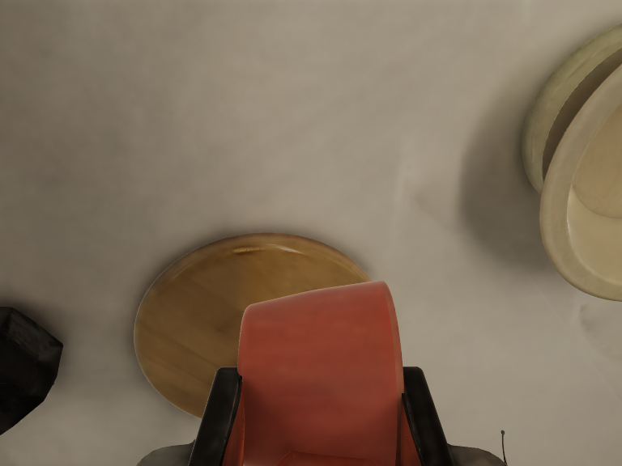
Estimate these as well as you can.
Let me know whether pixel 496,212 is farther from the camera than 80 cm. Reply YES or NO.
NO
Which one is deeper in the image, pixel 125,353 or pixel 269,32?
pixel 125,353
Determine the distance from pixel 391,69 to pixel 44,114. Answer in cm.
17.7 cm
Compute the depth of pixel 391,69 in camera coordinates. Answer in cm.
27.8 cm
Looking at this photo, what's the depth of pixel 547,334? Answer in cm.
39.6 cm
